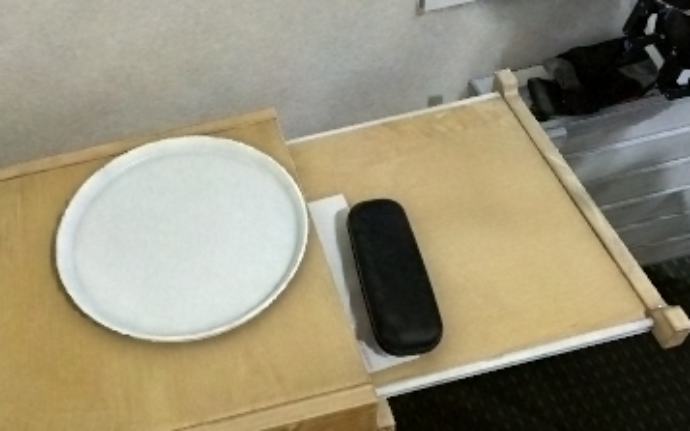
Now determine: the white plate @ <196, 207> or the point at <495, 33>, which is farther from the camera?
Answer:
the point at <495, 33>
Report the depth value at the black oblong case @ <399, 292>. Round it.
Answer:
29 inches
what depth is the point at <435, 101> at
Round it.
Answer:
44 inches
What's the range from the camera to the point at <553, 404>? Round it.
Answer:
58 inches
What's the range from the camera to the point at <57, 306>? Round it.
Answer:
28 inches
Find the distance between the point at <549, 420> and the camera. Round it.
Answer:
57 inches
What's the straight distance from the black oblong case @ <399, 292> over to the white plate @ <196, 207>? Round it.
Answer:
9 inches
